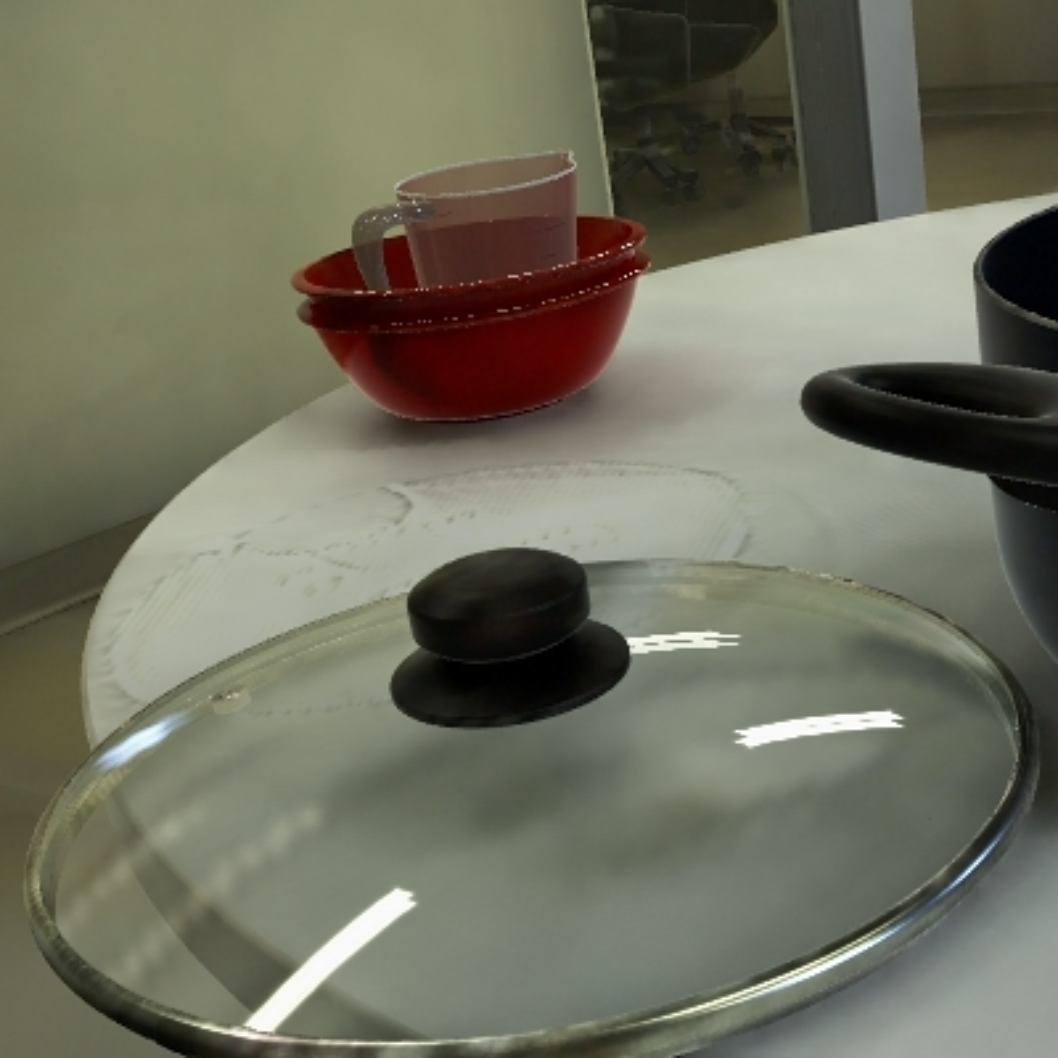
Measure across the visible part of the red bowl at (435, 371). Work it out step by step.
Real size ~ 12.7 cm
Opposite edges: (341, 368), (624, 325)
Apparent size = sqrt((624 - 341)**2 + (368 - 325)**2) = 286 px
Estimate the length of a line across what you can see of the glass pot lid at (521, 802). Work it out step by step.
Real size ~ 23.6 cm
Opposite edges: (50, 802), (1031, 802)
Apparent size = 1031 - 50 = 981 px
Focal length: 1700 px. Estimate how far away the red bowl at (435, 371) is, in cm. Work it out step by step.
Depth = focal length * real size / apparent size = 1700 * 12.7 / 286 = 75.5 cm
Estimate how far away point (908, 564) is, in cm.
53.1
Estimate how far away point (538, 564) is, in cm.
41.0
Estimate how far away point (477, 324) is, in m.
0.704
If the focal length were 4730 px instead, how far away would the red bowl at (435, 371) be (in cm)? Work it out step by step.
Depth = focal length * real size / apparent size = 4730 * 12.7 / 286 = 210.0 cm
